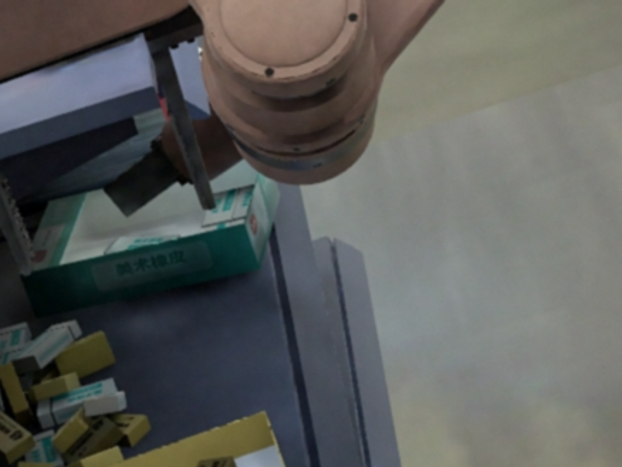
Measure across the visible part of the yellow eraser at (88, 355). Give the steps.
Physical size ≈ 3.7 cm
Opposite edges: (57, 369), (109, 346)
Size in pixels = √((109 - 57)² + (369 - 346)²) = 57 px
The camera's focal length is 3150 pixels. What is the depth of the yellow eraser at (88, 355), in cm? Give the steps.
Distance from the camera = focal length · physical size / size in pixels = 3150 · 3.7 / 57 = 204.5 cm
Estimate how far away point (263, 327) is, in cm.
203.8
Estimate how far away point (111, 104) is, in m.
1.54
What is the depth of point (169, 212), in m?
2.24
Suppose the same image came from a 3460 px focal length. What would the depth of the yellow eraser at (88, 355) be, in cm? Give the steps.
Distance from the camera = focal length · physical size / size in pixels = 3460 · 3.7 / 57 = 224.6 cm
